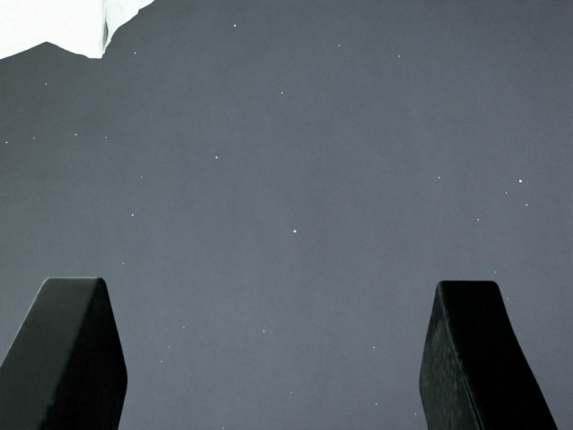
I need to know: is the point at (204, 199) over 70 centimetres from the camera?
No

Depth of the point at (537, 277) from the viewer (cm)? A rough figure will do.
Around 32 centimetres

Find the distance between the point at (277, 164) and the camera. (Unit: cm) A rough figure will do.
Around 33 centimetres

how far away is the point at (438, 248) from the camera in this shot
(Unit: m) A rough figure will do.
Around 0.32 metres

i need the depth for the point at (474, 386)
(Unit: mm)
Around 64 millimetres

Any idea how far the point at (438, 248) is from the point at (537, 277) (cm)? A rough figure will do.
Around 5 centimetres

